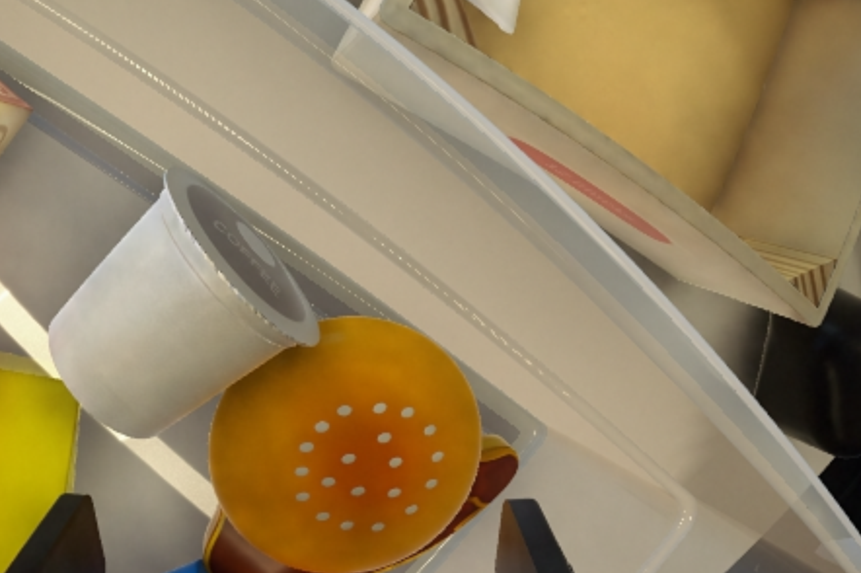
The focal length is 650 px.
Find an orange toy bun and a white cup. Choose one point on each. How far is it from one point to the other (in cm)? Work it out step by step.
Orange toy bun: at (297, 457), depth ≈ 14.6 cm
White cup: at (184, 326), depth ≈ 12.2 cm
Gap across the image ≈ 3.6 cm
Depth gap = 14.6 - 12.2 = 2.4 cm
Total distance = √(gap across the image² + depth gap²) = √(3.6² + 2.4²) = 4.3 cm
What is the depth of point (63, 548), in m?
0.106
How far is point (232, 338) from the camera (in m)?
0.125
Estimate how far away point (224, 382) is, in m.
0.136
